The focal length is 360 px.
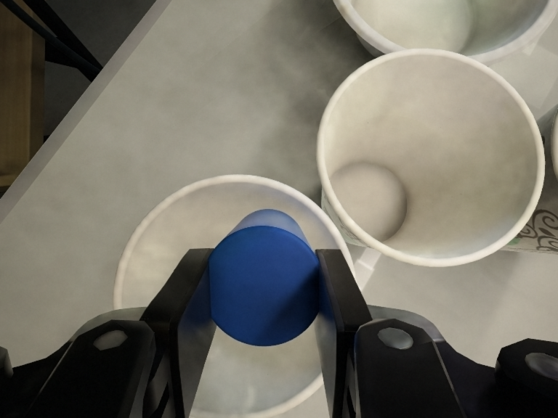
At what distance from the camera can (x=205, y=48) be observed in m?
0.275

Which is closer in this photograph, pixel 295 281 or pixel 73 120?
pixel 295 281

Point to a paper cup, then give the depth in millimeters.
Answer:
(421, 133), 200 millimeters

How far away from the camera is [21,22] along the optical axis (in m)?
0.410

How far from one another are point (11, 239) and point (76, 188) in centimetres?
5.4

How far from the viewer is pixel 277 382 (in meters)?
0.143

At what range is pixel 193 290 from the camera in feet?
0.239

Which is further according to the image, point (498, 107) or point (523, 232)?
point (523, 232)

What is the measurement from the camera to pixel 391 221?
0.245 metres

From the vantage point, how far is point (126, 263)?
13.3 centimetres

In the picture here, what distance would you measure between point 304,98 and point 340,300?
223 millimetres

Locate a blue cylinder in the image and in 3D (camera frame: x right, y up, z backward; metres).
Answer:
[256,289], at (-0.005, -0.019, -0.087)

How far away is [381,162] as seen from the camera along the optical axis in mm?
246

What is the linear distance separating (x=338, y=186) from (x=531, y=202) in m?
0.125

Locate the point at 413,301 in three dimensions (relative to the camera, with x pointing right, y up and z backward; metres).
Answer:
(0.090, -0.062, -0.243)

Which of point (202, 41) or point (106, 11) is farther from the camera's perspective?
point (106, 11)

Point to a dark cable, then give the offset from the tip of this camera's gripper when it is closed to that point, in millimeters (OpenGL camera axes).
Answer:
(67, 51), offset (-229, 194, -300)

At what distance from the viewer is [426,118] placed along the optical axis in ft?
0.616

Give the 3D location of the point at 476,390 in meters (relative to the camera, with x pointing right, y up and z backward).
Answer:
(0.028, -0.025, -0.051)

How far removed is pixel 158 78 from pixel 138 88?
17 millimetres
